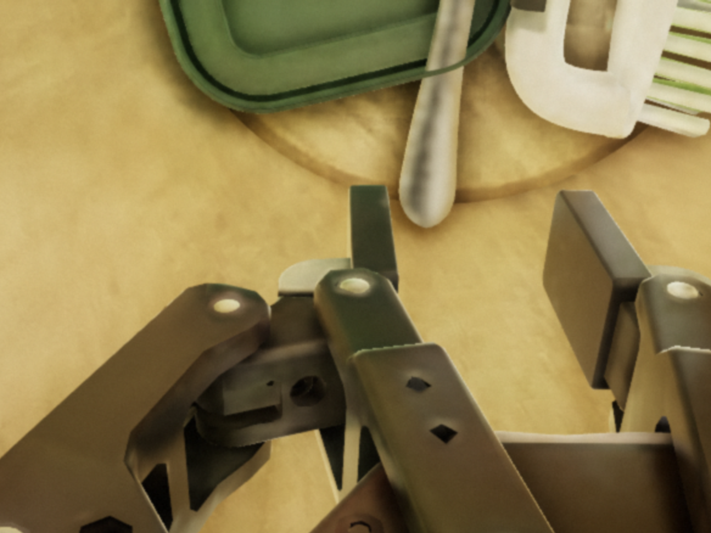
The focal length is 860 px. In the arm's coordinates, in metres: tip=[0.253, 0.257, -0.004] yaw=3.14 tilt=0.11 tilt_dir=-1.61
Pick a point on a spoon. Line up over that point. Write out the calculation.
Spoon: at (436, 95)
Going straight down, the gripper lands at: (428, 156)
Offset right in the image ≈ 0.001 m
Offset up in the image ≈ 0.016 m
Image right, in the arm's axes = (cos(yaw), sin(yaw)) = (cos(3.14), sin(3.14)) = (-1.000, 0.002)
Image up, in the arm's axes = (-sin(yaw), cos(yaw)) = (-0.002, -1.000)
Move = offset right × image right + offset up × image up = 0.001 × (-1.000, 0.002) + 0.016 × (-0.002, -1.000) = (-0.001, -0.016) m
New position = tip + move = (0.253, 0.257) + (-0.001, -0.016) = (0.252, 0.241) m
Length of the move = √((-0.001)² + (-0.016)²) = 0.016 m
Lined up before moving (within 0.02 m)? 0.016 < 0.02, so yes
